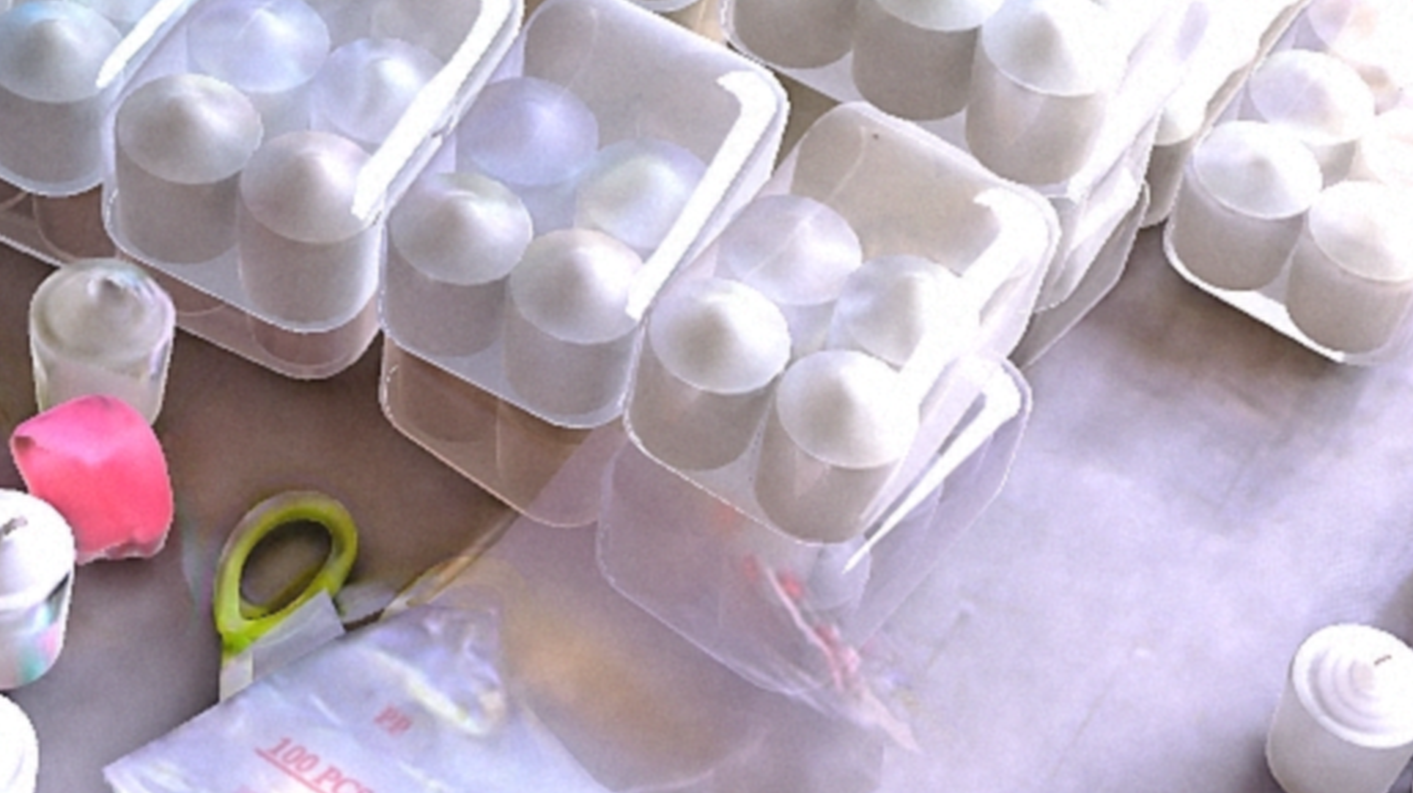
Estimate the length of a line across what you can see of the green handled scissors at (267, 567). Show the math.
True size ≈ 4.4 cm
Endpoints: (214, 602), (348, 516)
Size in the image = sqrt((348 - 214)^2 + (602 - 516)^2) = 159 px
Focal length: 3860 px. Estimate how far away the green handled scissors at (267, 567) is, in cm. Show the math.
Depth = focal length * true size / size in the image = 3860 * 4.4 / 159 = 106.8 cm
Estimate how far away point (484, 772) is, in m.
0.98
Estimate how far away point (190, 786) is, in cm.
97.5
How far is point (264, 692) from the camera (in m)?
0.99
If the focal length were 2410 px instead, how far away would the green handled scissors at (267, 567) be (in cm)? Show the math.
Depth = focal length * true size / size in the image = 2410 * 4.4 / 159 = 66.7 cm
